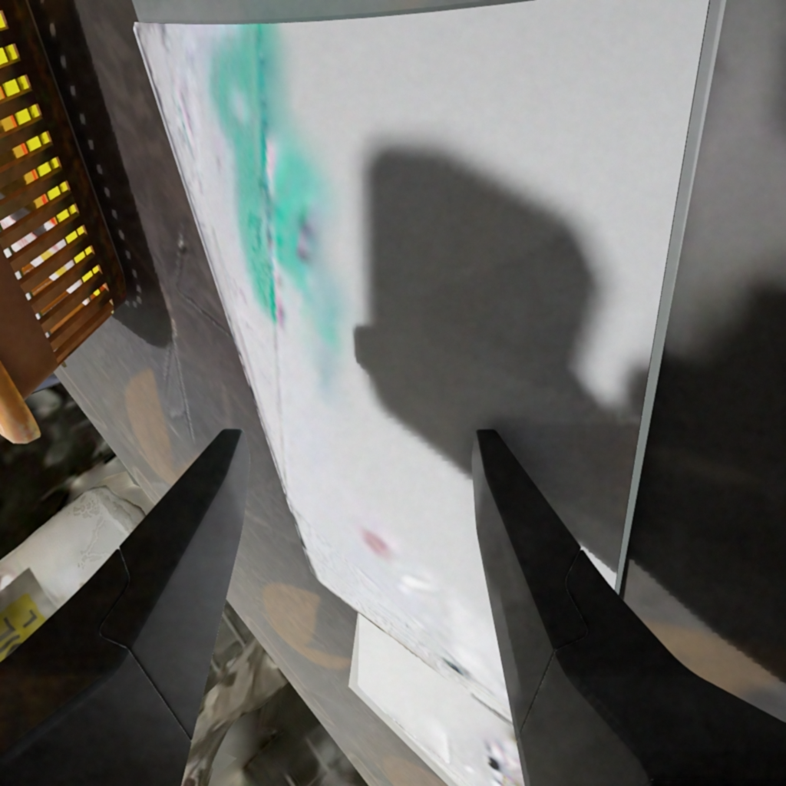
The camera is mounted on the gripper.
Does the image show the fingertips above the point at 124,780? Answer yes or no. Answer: yes
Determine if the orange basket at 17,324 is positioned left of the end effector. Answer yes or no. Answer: yes
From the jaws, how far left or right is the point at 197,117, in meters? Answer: left by 0.038
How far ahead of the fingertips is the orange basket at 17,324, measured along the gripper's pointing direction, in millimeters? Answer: 69
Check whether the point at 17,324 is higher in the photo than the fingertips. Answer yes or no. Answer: yes
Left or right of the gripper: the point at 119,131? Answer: left
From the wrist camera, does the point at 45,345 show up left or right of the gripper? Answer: left
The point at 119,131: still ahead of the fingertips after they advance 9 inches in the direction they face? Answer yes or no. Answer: no
